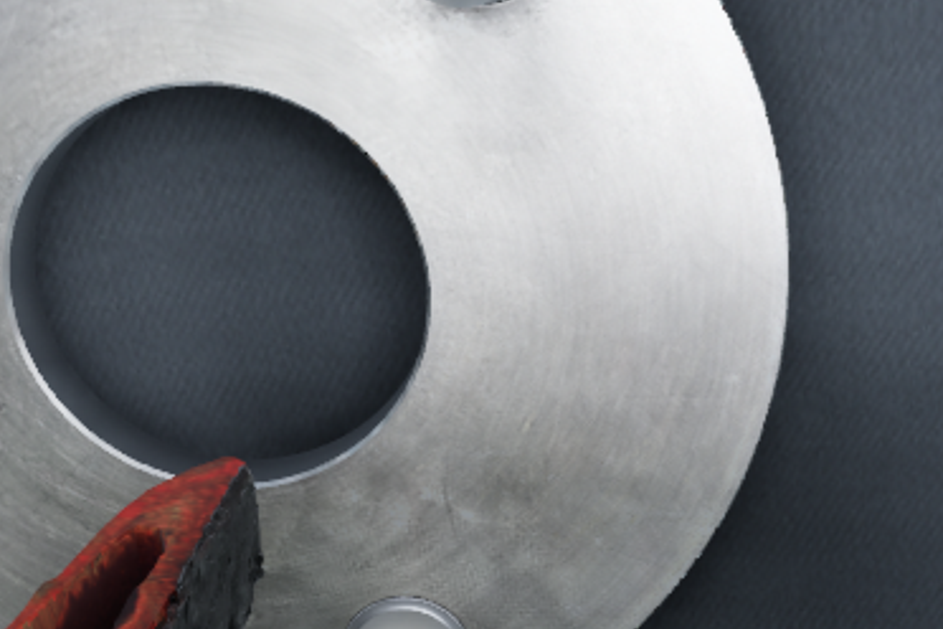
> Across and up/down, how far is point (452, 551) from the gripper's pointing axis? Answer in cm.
left 2.1 centimeters, down 3.2 centimeters
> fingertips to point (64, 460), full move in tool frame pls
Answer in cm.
left 6.9 centimeters, down 2.0 centimeters, forward 4.3 centimeters
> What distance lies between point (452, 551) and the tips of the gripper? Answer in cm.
5.6 centimeters
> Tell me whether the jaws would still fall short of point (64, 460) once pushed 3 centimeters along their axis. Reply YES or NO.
YES
